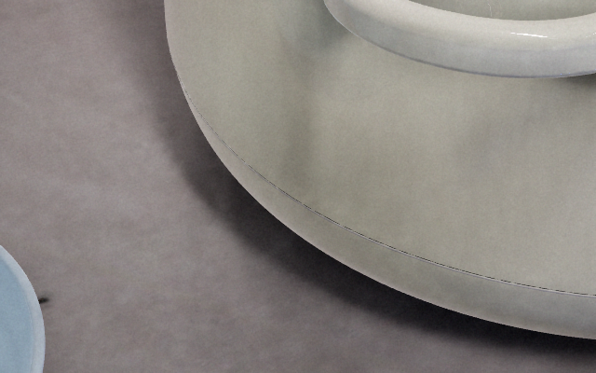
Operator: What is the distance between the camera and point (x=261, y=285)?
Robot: 42 centimetres
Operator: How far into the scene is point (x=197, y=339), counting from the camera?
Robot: 41 centimetres
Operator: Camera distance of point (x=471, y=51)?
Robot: 30 centimetres
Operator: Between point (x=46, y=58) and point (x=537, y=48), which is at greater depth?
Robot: Point (x=46, y=58)
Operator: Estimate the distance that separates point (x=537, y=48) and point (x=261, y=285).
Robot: 15 centimetres
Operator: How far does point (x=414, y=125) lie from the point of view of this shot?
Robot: 36 centimetres
